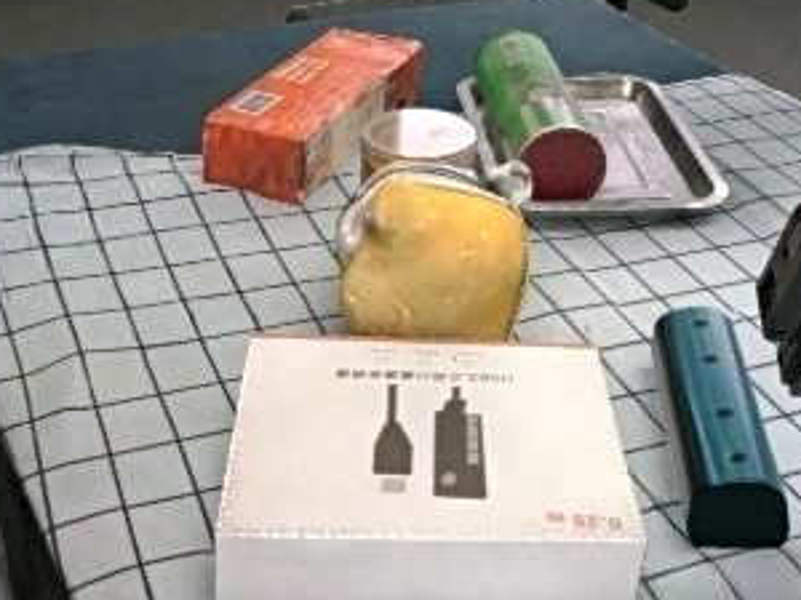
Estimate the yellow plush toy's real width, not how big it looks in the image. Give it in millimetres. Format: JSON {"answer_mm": 113}
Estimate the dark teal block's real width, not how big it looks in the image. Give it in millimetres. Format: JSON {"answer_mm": 52}
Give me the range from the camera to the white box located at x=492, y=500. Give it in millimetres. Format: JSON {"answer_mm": 596}
